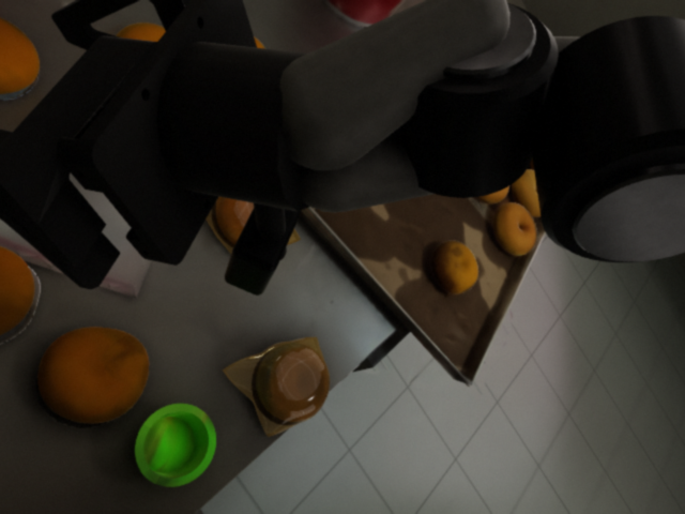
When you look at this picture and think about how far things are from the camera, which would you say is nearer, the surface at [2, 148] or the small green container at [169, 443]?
The surface at [2, 148].

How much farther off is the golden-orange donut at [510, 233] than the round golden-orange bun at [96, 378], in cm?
Approx. 35.7 cm.

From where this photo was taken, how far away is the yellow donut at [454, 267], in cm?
Approx. 71.5 cm.

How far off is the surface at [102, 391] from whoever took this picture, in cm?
Approx. 44.9 cm.

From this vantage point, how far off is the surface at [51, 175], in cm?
Approx. 15.9 cm.

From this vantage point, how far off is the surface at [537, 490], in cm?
Approx. 176.0 cm.

